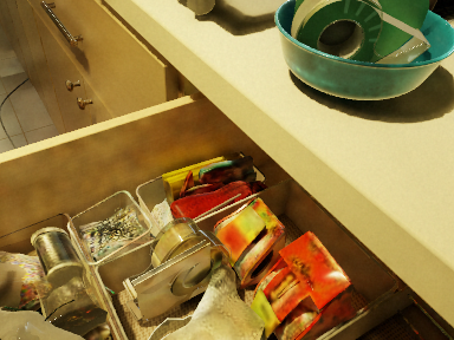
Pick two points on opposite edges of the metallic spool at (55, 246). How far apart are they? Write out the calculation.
Real size ≈ 3.4 cm
Edge pixels: (37, 255), (70, 240)
Size in pixels = sqrt((70 - 37)^2 + (255 - 240)^2) = 36 px
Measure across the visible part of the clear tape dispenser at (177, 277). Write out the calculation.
Real size ≈ 10.5 cm
Edge pixels: (132, 314), (222, 243)
Size in pixels = sqrt((222 - 132)^2 + (314 - 243)^2) = 115 px
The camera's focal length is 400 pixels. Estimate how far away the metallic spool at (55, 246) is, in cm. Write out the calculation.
Depth = focal length * real size / size in pixels = 400 * 3.4 / 36 = 37.8 cm
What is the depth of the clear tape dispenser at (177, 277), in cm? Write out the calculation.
Depth = focal length * real size / size in pixels = 400 * 10.5 / 115 = 36.5 cm
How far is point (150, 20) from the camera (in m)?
0.39
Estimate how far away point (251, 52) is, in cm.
33.4
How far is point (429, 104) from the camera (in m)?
0.28
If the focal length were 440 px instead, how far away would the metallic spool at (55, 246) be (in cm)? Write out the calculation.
Depth = focal length * real size / size in pixels = 440 * 3.4 / 36 = 41.6 cm
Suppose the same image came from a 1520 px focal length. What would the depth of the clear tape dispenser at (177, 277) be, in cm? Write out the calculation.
Depth = focal length * real size / size in pixels = 1520 * 10.5 / 115 = 138.8 cm
